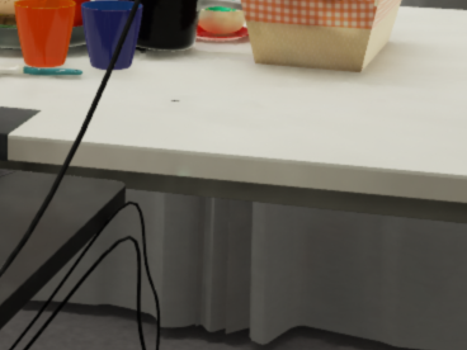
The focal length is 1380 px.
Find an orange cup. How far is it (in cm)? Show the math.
Location: (48, 22)
Edges: (18, 32), (71, 32)
Size in the image = 71 − 18 = 53 px
Real size ≈ 6.6 cm
Depth = focal length × real size ÷ size in the image = 1380 × 6.6 ÷ 53 = 171.8 cm
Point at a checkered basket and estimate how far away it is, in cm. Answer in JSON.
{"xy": [301, 42], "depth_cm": 173.7}
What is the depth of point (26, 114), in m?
1.51
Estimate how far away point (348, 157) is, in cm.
136.2
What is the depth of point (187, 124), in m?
1.48
